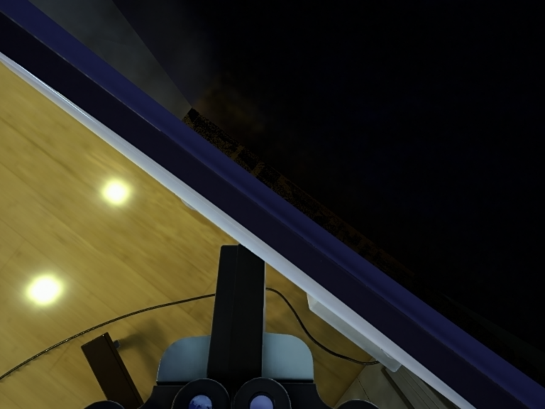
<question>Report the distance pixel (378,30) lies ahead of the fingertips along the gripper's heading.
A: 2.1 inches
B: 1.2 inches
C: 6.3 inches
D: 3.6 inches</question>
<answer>C</answer>
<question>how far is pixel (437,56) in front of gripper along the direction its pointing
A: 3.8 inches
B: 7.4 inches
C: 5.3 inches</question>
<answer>C</answer>
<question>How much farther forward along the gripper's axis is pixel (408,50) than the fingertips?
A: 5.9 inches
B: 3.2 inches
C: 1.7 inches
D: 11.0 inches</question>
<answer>A</answer>
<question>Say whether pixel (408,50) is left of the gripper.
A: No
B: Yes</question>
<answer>A</answer>
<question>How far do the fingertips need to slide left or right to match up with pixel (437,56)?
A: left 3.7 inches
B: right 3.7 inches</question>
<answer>B</answer>
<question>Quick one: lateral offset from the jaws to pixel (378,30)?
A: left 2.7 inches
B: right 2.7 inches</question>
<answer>B</answer>
